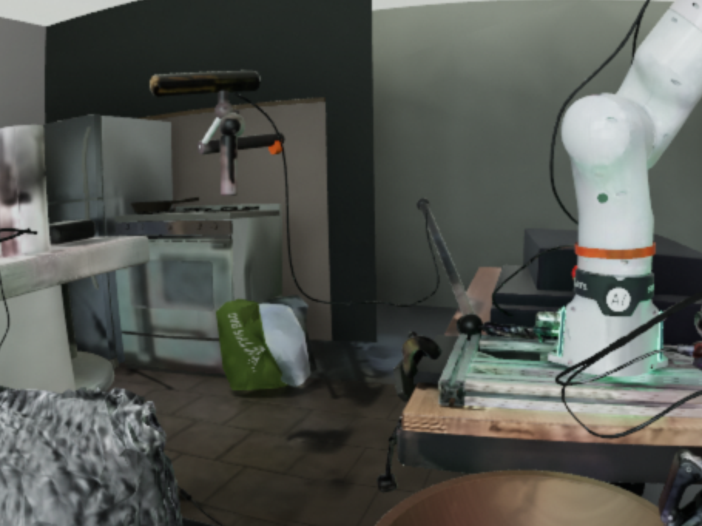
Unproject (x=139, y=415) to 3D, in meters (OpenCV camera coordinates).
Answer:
(-0.120, 0.083, 0.311)

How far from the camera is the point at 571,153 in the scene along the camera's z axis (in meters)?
0.709

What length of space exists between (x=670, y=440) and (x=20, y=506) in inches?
29.65

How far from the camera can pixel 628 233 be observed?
734 mm

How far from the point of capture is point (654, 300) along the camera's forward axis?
3.176ft

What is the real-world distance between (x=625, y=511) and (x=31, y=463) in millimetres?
535

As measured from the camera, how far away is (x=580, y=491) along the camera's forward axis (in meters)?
0.557

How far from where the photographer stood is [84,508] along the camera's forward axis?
0.307 m

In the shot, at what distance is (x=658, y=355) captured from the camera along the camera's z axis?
777 mm

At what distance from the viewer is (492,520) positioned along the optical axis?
57.8cm

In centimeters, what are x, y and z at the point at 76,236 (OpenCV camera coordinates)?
(-69.2, -7.9, 138.5)

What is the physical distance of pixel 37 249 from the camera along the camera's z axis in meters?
1.173

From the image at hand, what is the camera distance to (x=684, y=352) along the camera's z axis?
458mm

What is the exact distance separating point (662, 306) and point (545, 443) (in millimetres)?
392

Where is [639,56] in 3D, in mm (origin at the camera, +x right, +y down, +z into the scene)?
(379, -287, 697)
